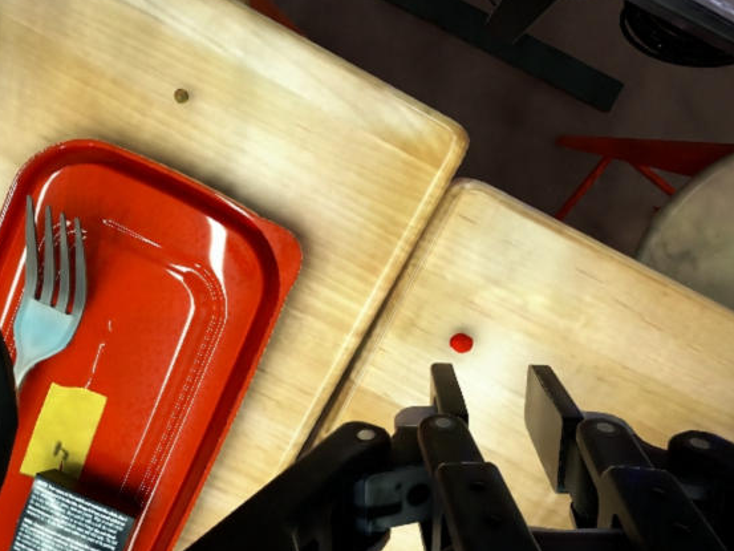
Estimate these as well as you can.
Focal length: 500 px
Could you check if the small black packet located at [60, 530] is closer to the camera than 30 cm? yes
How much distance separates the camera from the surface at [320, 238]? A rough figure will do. It's roughly 21 cm from the lens.
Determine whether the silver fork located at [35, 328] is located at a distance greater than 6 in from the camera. yes
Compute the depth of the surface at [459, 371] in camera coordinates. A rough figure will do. That's 22 cm.
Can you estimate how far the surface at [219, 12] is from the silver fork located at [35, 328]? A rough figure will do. Roughly 15 cm in a straight line.
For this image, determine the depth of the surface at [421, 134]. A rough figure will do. The depth is 19 cm.
